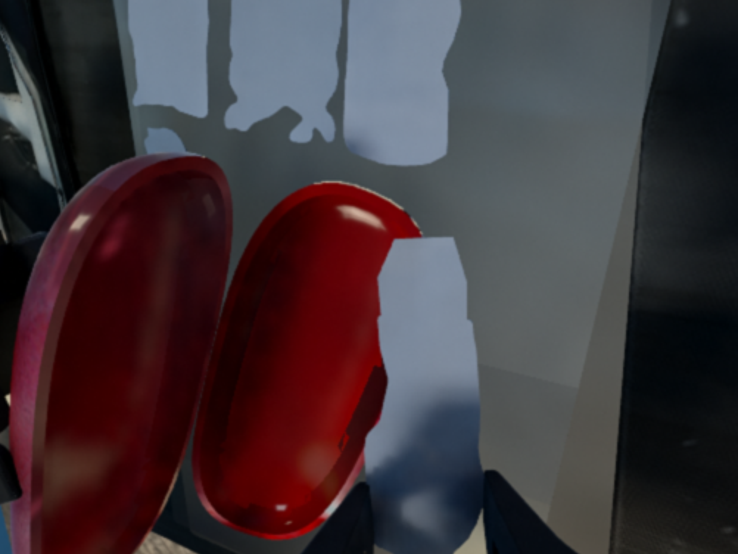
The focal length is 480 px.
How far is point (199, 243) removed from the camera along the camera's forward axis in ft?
0.521

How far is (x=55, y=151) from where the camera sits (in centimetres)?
28.0

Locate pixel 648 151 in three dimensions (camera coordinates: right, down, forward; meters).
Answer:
(0.085, -0.038, 0.138)

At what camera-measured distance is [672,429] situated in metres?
0.145

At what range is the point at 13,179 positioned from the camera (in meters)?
0.306

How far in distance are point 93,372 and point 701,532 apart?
0.676 feet

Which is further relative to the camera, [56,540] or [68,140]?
[68,140]

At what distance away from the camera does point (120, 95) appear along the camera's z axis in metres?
0.255

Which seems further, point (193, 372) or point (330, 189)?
point (193, 372)

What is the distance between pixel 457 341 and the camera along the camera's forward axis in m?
0.092

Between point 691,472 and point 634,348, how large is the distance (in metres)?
0.047

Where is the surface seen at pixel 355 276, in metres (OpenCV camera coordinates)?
(-0.003, 0.001, 0.179)

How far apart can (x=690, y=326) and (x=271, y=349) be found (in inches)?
6.00

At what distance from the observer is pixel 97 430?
17.2 cm

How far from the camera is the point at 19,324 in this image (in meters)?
0.110

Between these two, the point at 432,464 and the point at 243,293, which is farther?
the point at 243,293

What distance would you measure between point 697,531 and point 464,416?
12.1cm
